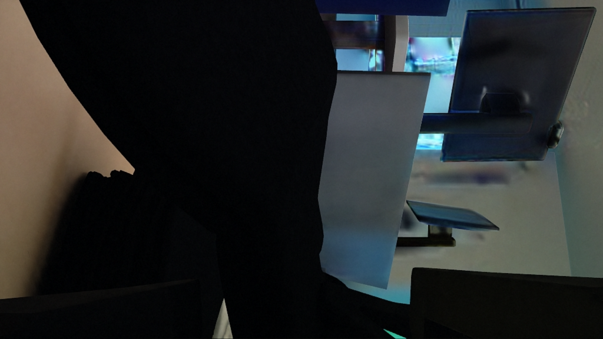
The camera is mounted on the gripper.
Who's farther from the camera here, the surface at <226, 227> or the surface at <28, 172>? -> the surface at <28, 172>
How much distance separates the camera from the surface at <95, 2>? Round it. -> 9cm
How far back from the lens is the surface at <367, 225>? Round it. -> 199cm
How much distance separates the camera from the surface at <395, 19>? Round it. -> 141cm
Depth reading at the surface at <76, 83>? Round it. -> 10cm
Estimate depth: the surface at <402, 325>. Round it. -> 22cm
